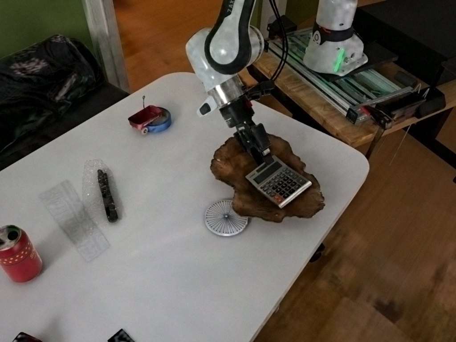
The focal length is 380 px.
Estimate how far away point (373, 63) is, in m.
1.30
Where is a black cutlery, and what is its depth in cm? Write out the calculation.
Location: (95, 203)
Endpoints: (82, 199), (116, 188)
Size in pixels = √((116 − 82)² + (199 − 188)²) = 36 px
Real size ≈ 8.3 cm
Distance from the camera = focal length × real size ÷ size in pixels = 380 × 8.3 ÷ 36 = 87.6 cm
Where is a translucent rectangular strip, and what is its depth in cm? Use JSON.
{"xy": [68, 214], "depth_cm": 89.7}
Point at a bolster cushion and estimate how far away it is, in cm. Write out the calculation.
Location: (64, 63)
Endpoints: (16, 51), (56, 119)
Size in pixels = √((56 − 16)² + (119 − 51)²) = 79 px
Real size ≈ 29.0 cm
Distance from the camera = focal length × real size ÷ size in pixels = 380 × 29.0 ÷ 79 = 139.5 cm
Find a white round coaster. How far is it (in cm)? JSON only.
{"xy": [217, 213], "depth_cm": 90.6}
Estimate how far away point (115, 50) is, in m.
1.77
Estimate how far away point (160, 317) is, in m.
0.74
